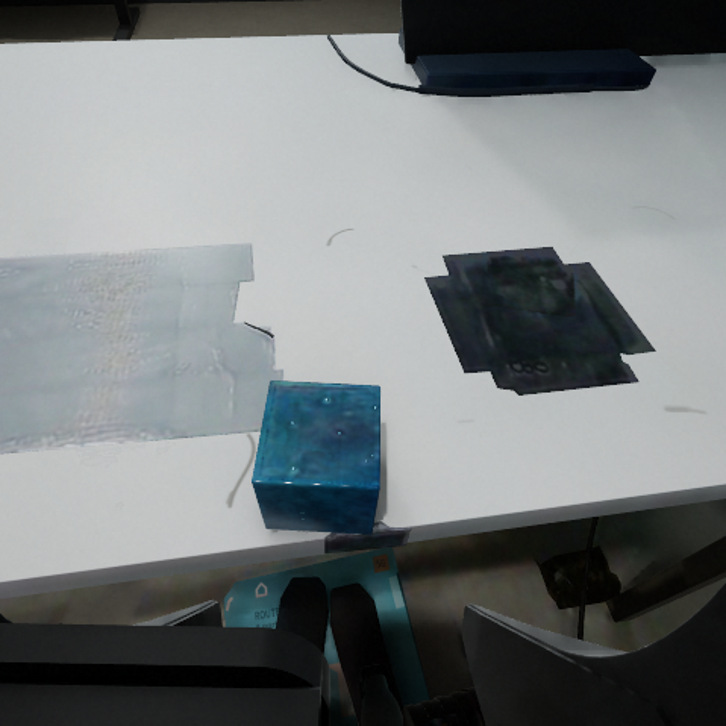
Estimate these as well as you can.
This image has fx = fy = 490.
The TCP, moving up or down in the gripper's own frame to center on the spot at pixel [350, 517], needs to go 4 centimeters down.
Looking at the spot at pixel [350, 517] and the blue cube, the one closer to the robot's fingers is the blue cube.
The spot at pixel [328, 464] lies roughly 8 centimeters from the fingertips.
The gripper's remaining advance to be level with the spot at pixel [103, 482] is 12 centimeters.
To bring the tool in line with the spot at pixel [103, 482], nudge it left.
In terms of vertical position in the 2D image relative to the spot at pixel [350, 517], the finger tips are further down.
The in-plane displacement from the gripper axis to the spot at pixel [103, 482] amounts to 14 centimeters left and 5 centimeters down.
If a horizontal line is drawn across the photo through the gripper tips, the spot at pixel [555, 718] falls below it.
